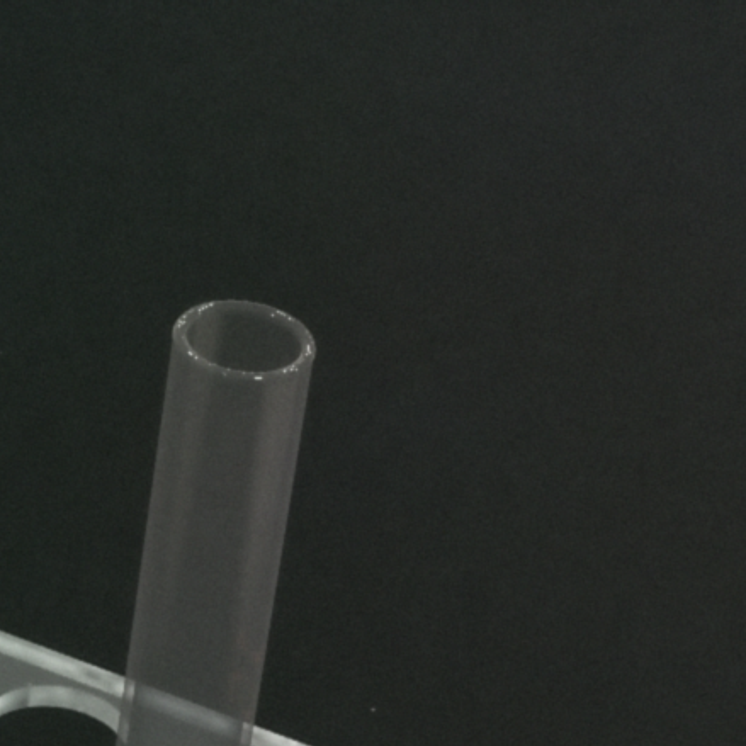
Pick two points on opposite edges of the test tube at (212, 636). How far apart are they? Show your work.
True size: about 1.5 cm
Edge pixels: (132, 626), (266, 644)
Size in the image = sqrt((266 - 132)^2 + (644 - 626)^2) = 135 px
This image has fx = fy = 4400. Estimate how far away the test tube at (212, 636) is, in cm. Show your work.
Distance = focal length * true size / size in the image = 4400 * 1.5 / 135 = 48.9 cm
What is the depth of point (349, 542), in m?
0.72
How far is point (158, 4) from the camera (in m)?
0.85
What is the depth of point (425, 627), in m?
0.70
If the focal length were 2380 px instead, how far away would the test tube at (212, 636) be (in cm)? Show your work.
Distance = focal length * true size / size in the image = 2380 * 1.5 / 135 = 26.4 cm
